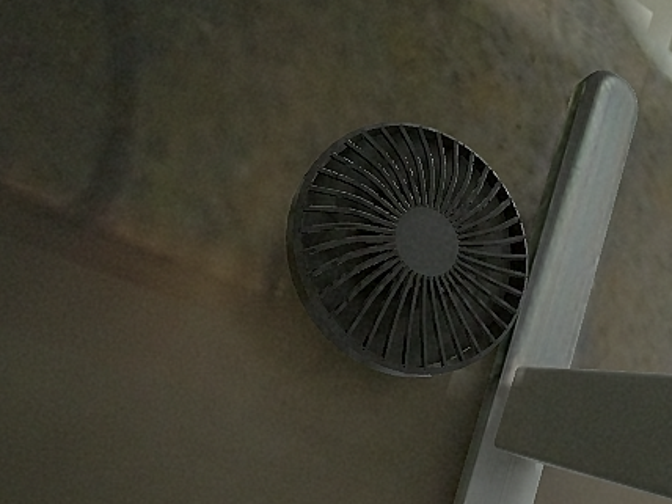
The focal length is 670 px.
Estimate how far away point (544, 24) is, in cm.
68.5
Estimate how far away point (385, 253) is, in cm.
51.0
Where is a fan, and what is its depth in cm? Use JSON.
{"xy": [379, 200], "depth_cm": 51.3}
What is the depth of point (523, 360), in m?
0.626
